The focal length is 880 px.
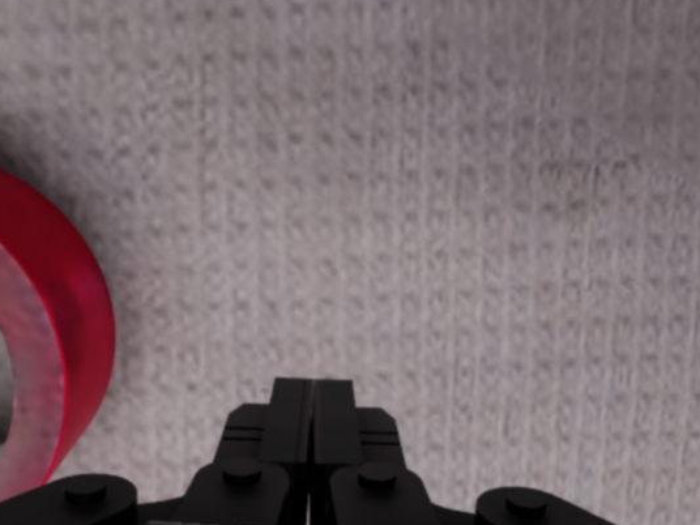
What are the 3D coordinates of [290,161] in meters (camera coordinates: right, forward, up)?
(-0.016, 0.239, 0.027)

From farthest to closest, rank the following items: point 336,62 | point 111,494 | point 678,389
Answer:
point 678,389 → point 336,62 → point 111,494

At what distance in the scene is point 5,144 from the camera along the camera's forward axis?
0.24 meters

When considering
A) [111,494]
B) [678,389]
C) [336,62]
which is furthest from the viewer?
[678,389]

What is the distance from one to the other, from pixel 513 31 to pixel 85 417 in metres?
0.15

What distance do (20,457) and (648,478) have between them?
0.17m

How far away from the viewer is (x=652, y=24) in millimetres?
234

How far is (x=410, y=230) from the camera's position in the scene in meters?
0.24

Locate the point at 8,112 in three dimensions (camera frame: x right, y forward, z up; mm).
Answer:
(-91, 236, 40)

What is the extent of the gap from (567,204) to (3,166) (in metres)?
0.15

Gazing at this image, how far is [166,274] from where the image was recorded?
0.24 metres

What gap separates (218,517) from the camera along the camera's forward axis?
0.335 ft

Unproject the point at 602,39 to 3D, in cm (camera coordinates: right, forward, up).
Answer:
(6.7, 23.4, 5.9)

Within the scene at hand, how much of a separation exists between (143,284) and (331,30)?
0.283 feet

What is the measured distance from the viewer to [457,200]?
0.795ft

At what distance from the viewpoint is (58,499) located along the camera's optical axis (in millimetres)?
105

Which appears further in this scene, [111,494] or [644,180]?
[644,180]

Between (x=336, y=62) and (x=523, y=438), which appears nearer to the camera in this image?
(x=336, y=62)

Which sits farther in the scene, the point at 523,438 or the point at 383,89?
the point at 523,438

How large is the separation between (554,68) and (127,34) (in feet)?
0.37

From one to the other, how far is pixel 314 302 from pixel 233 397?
0.120ft

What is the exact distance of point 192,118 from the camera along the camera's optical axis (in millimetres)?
237

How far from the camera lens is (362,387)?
0.25 metres
